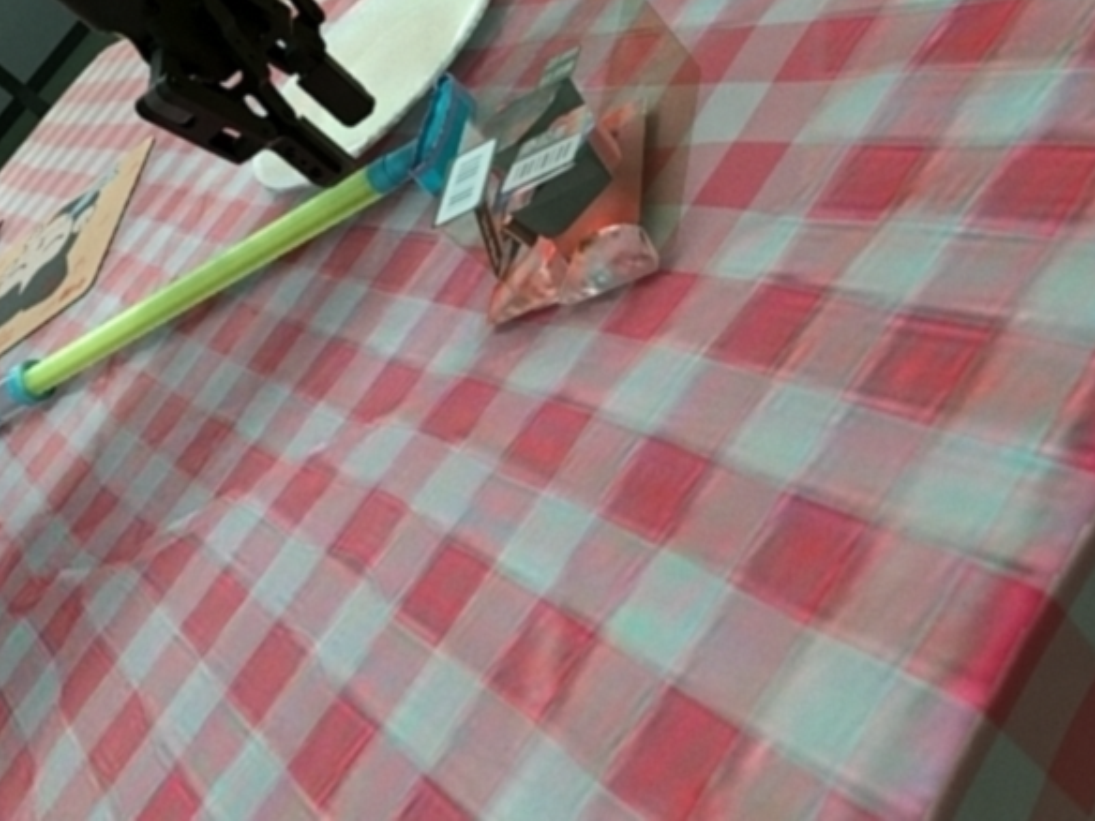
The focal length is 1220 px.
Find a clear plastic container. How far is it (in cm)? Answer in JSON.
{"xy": [645, 145], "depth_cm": 44.9}
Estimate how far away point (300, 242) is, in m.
0.67
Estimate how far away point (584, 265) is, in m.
0.45
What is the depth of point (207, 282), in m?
0.70
